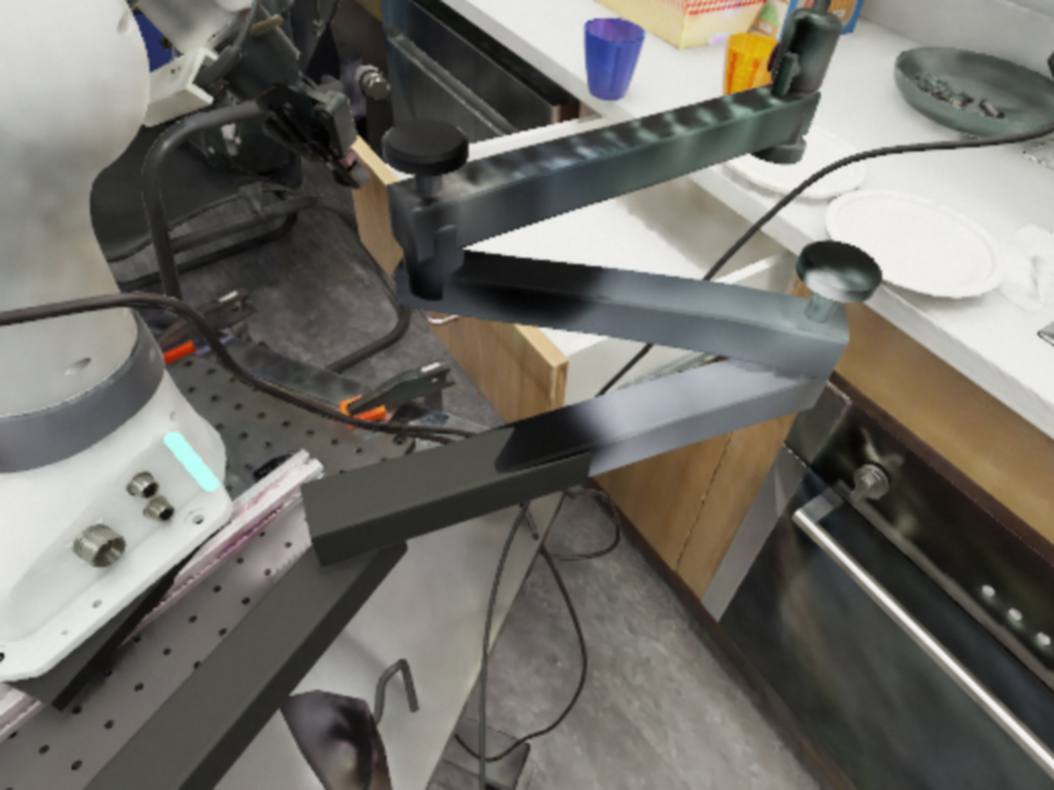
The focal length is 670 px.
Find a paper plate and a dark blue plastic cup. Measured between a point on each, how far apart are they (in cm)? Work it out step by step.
Paper plate: pixel (928, 252), depth ≈ 68.7 cm
Dark blue plastic cup: pixel (608, 48), depth ≈ 81.6 cm
Gap across the image ≈ 42.3 cm
Depth gap = 81.6 - 68.7 = 12.9 cm
Distance = √(gap across the image² + depth gap²) = √(42.3² + 12.9²) = 44.2 cm
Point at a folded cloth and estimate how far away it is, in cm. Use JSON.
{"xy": [1042, 283], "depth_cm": 68.2}
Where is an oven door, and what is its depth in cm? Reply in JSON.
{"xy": [856, 690], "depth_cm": 92.1}
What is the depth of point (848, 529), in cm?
81.8
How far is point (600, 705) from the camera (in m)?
1.198
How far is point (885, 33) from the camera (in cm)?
118.2
